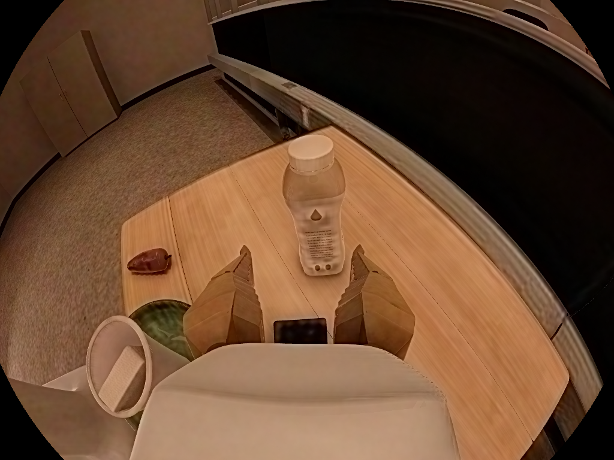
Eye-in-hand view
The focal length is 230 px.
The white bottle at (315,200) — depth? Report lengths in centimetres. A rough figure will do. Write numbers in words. Twenty centimetres
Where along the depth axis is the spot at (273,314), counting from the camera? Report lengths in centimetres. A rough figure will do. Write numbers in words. Thirty centimetres
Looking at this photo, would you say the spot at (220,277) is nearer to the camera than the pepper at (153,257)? Yes
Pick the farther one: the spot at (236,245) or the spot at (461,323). The spot at (236,245)
